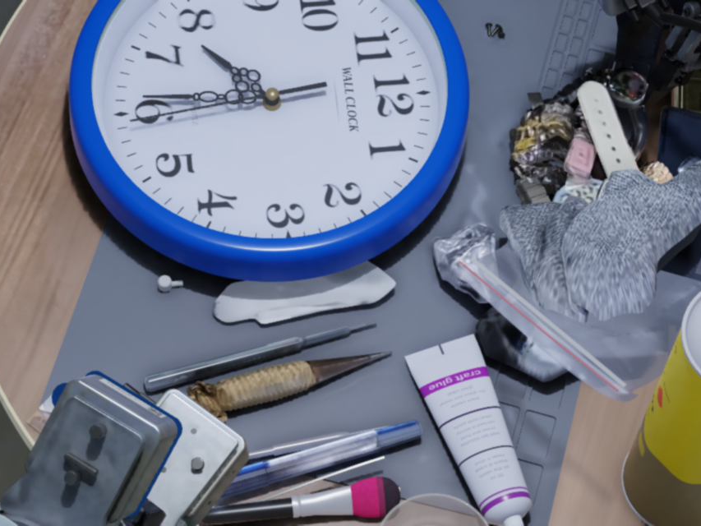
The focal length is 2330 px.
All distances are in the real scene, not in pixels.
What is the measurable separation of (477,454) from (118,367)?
0.720 ft

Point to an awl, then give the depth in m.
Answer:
[317,371], 1.376 m

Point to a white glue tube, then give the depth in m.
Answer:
(499, 472), 1.336 m

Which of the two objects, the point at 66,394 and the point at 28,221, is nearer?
the point at 66,394

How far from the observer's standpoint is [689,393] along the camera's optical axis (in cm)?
120.4

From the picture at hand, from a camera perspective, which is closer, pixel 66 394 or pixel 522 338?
pixel 66 394

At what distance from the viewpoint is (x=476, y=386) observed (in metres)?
1.371

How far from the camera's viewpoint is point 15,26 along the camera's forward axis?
1.488 m

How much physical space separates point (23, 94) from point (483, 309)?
12.62 inches

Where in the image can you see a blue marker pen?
(320, 459)

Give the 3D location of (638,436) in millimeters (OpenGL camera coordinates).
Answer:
(163, -98, -1319)

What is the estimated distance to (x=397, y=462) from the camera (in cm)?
136.3

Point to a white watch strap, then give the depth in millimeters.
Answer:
[610,149], 1422 millimeters

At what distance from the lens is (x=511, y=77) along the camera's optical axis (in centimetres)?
148.8

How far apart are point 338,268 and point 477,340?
9.6 cm

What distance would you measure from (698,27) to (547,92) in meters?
0.216

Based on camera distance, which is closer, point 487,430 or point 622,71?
point 487,430

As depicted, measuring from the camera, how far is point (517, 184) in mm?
1441

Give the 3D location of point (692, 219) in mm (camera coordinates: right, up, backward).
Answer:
(198, 25, -1352)

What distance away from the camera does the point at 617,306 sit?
133.1 centimetres

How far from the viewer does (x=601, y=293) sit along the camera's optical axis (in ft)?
4.358
